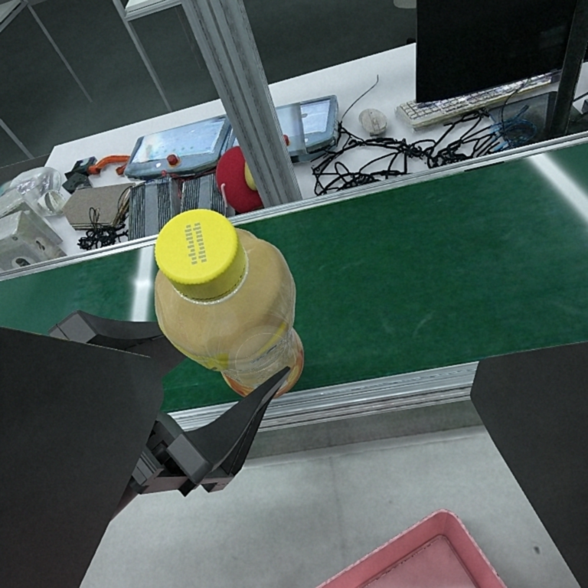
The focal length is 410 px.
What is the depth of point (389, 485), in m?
0.512
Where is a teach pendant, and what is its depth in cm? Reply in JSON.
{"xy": [205, 137], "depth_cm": 109.2}
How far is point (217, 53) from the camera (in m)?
0.486
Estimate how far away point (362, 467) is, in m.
0.533
